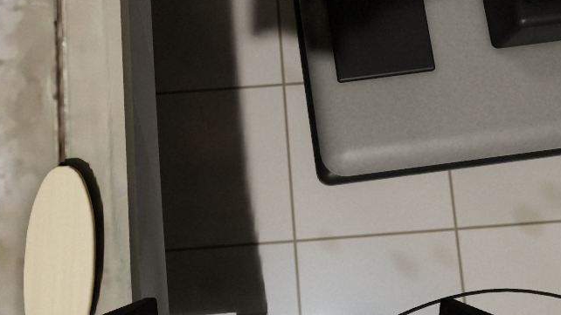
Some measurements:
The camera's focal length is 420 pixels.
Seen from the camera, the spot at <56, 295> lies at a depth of 20.1 centimetres.
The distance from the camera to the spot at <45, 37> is 22.7 centimetres.
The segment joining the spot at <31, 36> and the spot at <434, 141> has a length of 53.7 centimetres.
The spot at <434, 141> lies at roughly 62.4 centimetres from the camera.
